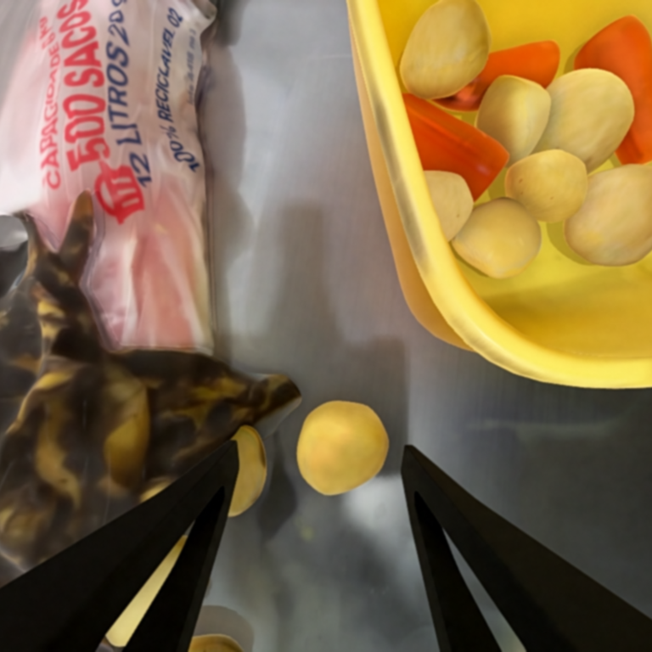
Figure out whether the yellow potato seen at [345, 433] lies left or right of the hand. To reach the yellow potato seen at [345, 433], the hand has to go right.
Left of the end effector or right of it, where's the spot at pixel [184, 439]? To grasp the spot at pixel [184, 439], the jaws have to slide left.
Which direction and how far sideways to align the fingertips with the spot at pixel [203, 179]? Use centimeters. Measured sideways from the fingers, the position of the spot at pixel [203, 179] is 7.1 centimeters to the left.
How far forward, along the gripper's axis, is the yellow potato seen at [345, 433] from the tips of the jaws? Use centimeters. In the gripper's forward direction, the gap from the tips to the yellow potato seen at [345, 433] measures 1.7 centimeters.
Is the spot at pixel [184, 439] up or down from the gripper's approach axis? To aim directly at the spot at pixel [184, 439], the end effector must shift, in its own frame, down.
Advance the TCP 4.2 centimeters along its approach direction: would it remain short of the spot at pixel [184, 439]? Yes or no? no
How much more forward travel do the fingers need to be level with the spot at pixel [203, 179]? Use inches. To be level with the spot at pixel [203, 179], the gripper must still advance 3.7 inches.
